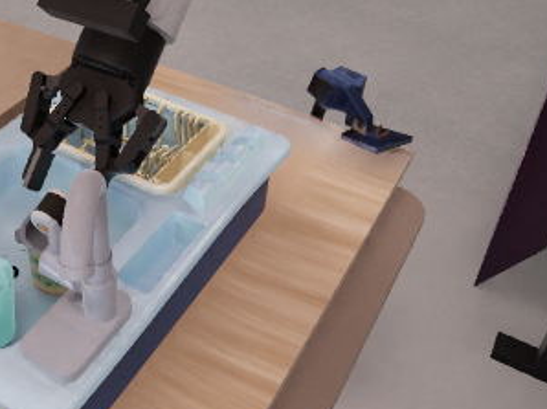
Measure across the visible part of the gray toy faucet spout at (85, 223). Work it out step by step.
Physical size: about 7.2 cm
Endpoints: (85, 168), (85, 280)
Size in the image = 280 - 168 = 112 px
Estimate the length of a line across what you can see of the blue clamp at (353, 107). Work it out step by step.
Physical size: about 14.2 cm
Endpoints: (312, 78), (406, 144)
Size in the image = sqrt((406 - 312)^2 + (144 - 78)^2) = 115 px
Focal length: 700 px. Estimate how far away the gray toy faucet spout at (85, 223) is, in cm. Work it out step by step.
Distance from the camera = focal length * physical size / size in the image = 700 * 7.2 / 112 = 45.0 cm
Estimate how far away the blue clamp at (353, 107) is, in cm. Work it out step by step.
Distance from the camera = focal length * physical size / size in the image = 700 * 14.2 / 115 = 86.4 cm
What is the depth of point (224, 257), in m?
0.70
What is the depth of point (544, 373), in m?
1.38
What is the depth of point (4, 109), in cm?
96.8
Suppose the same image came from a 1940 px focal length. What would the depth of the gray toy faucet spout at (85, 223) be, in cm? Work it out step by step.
Distance from the camera = focal length * physical size / size in the image = 1940 * 7.2 / 112 = 124.7 cm
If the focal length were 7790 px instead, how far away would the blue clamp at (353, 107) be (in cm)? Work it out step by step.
Distance from the camera = focal length * physical size / size in the image = 7790 * 14.2 / 115 = 961.9 cm
